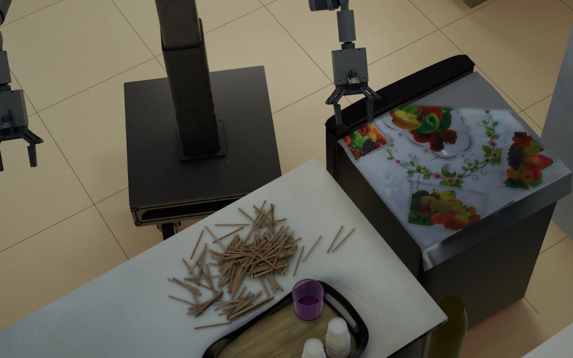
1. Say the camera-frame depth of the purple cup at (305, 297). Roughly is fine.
About 9ft
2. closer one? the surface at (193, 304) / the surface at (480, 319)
The surface at (193, 304)
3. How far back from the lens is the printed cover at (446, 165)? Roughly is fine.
About 10ft
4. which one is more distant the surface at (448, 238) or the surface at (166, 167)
The surface at (166, 167)
